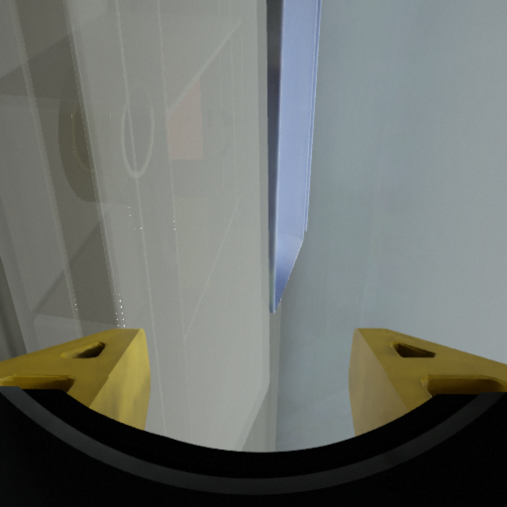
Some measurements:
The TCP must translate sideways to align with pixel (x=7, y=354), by 3 inches to the left.
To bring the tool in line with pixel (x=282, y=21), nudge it right.
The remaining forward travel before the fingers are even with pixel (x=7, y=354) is 2 inches.
